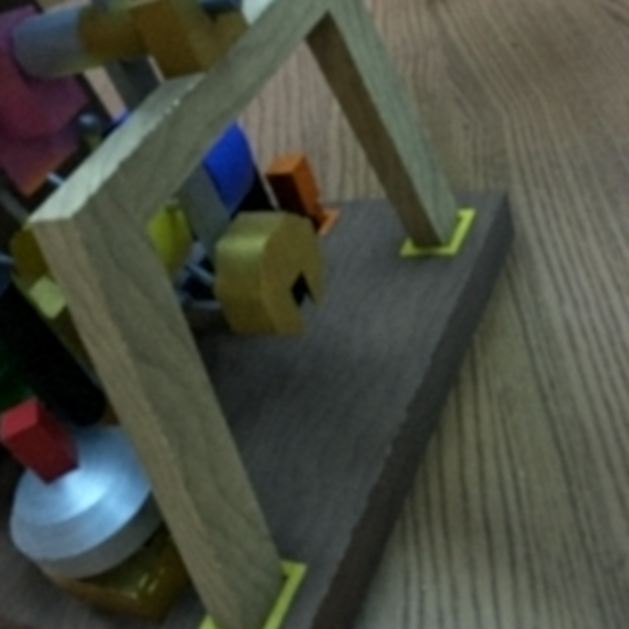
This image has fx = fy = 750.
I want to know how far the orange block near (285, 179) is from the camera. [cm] 31
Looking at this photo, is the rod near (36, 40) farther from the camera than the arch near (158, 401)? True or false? true
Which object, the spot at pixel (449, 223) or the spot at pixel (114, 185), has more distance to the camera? spot at pixel (449, 223)
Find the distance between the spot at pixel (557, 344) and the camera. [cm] 26
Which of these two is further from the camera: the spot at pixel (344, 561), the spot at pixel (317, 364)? spot at pixel (317, 364)
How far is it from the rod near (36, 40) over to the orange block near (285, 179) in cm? 13
